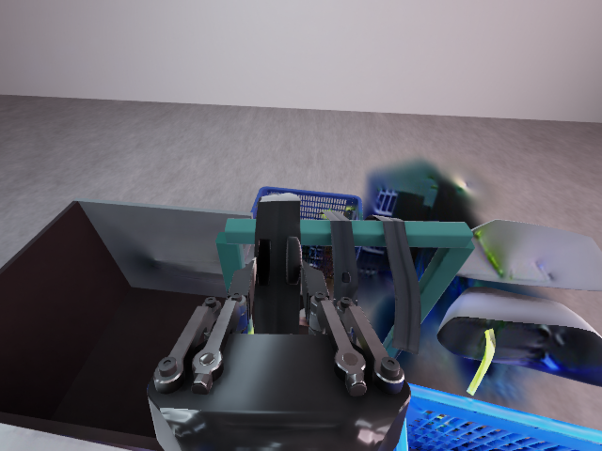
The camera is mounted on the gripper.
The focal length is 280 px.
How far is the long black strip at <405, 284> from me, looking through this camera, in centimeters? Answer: 37.0 centimeters
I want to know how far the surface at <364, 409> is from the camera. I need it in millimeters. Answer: 93 millimeters
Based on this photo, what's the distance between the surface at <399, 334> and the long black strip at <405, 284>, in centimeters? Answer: 6.3 centimeters
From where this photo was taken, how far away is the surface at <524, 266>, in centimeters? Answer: 117.6 centimeters
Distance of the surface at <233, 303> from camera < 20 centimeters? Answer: yes
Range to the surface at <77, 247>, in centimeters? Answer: 87.4 centimeters
